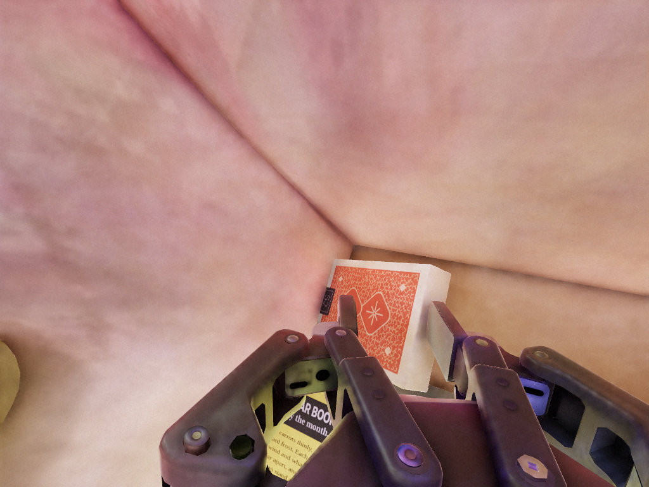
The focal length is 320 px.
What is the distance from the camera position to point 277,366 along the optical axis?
101mm

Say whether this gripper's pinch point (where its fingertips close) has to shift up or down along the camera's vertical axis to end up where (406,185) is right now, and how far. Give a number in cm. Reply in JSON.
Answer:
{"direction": "up", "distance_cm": 6.4}

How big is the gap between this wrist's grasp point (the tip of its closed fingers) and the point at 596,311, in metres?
0.126

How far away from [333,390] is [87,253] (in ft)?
0.323

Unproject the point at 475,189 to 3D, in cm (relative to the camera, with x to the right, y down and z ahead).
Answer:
(6.4, -2.3, 13.4)

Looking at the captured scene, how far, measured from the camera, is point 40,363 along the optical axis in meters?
0.096

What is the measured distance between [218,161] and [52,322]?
82mm

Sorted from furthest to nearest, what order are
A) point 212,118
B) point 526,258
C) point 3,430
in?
point 526,258
point 212,118
point 3,430

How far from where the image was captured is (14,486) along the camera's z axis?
0.312ft

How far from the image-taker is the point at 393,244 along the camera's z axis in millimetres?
238

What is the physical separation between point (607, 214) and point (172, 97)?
6.70 inches

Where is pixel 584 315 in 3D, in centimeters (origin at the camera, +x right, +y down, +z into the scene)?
(15.3, 4.2, 18.7)

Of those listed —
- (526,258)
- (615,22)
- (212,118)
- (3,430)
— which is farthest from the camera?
(526,258)

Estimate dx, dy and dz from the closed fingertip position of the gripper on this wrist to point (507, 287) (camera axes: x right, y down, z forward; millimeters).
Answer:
(87, -8, 40)

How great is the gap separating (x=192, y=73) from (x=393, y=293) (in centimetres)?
14.4

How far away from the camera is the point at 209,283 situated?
5.82 inches

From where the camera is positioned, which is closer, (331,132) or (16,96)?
(16,96)

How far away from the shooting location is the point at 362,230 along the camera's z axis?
23.0 centimetres

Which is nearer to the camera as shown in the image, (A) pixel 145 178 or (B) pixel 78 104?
(B) pixel 78 104

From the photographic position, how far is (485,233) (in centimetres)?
17.1

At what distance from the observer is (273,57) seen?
0.097m

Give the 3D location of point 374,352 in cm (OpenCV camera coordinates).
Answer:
(2.8, 6.3, 18.2)

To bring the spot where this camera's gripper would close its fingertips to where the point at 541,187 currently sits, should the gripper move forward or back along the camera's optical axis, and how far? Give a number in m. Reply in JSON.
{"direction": "back", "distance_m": 0.050}

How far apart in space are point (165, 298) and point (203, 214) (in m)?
0.039

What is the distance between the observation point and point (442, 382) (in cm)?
20.3

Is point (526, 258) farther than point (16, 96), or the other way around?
point (526, 258)

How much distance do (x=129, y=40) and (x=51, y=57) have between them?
0.024 meters
